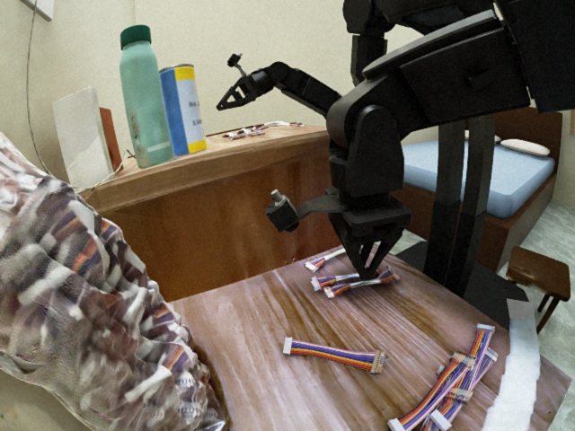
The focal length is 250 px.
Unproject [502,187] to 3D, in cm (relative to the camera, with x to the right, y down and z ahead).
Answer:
(117.1, -15.4, 100.0)

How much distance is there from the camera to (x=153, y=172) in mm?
263

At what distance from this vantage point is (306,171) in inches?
13.65

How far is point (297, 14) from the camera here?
144.3cm

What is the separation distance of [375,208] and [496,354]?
0.698ft

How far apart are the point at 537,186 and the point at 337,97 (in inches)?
67.55

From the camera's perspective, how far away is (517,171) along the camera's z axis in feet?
3.910

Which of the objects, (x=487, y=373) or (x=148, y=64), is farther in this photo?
(x=148, y=64)

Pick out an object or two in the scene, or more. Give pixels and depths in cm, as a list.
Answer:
- white box (73,124): 21.8 cm
- multicolored wire connector (416,417): 14.0 cm
- teal bottle (152,118): 27.8 cm
- brown wooden stool (536,277): 61.3 cm

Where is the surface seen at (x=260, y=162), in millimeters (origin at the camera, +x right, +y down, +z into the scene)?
(-34, -69, 315)

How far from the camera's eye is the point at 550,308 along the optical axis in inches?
21.68

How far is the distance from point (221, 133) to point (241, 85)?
185 mm

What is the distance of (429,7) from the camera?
326 mm

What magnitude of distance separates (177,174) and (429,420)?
366mm

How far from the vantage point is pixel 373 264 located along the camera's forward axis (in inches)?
11.01

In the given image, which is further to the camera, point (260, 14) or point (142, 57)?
point (260, 14)

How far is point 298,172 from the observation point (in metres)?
0.342
